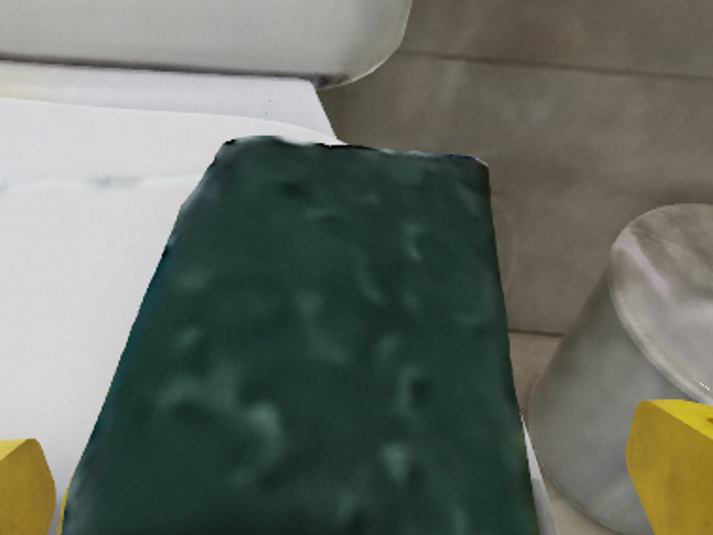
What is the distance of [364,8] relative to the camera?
0.227 meters

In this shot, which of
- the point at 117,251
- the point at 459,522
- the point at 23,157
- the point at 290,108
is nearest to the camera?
the point at 459,522

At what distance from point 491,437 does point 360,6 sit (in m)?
0.185

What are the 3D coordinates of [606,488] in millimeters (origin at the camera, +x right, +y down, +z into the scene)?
(209, 184, 513)

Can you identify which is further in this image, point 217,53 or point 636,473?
point 217,53

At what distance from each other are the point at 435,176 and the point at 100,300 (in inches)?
3.37

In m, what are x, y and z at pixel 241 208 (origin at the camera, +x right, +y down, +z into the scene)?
(-0.023, -0.012, 0.115)

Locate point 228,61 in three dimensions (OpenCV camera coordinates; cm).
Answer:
(-5.3, -8.5, 23.8)

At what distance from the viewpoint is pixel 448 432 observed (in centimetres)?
9.0

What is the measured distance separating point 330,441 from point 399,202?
5.7 cm

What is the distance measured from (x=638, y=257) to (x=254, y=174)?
1.321ft

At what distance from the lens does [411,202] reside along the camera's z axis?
0.415 ft

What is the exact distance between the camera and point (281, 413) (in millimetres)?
87

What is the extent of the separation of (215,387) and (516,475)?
4.7cm

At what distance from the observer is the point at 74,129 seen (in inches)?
7.22

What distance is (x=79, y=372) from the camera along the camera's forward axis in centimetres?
12.9

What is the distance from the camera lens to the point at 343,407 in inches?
3.48

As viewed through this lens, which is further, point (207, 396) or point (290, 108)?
point (290, 108)

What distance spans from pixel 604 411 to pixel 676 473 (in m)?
0.419

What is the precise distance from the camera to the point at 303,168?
5.11 inches

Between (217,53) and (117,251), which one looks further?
(217,53)

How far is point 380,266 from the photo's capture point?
108 millimetres

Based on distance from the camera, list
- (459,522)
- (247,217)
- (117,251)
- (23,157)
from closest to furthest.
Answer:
1. (459,522)
2. (247,217)
3. (117,251)
4. (23,157)
